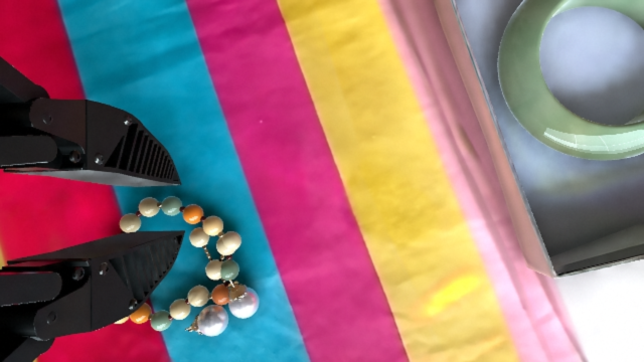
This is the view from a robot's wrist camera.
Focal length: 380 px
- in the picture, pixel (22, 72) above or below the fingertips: Above.
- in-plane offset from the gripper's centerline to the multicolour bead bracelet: 3 cm to the right and 2 cm down.
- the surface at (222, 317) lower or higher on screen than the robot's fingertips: Lower.
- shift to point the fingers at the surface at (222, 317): 3 cm to the right and 5 cm down.
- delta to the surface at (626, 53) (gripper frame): 21 cm to the right, 7 cm up and 1 cm forward.
